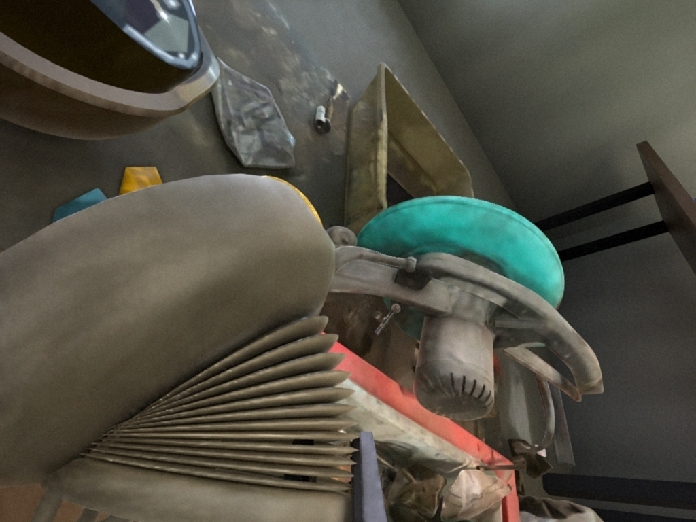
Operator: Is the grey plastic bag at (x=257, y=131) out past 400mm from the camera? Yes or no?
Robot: yes
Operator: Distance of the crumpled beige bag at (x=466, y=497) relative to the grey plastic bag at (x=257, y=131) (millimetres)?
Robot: 829
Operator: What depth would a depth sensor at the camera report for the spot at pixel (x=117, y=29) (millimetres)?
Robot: 455
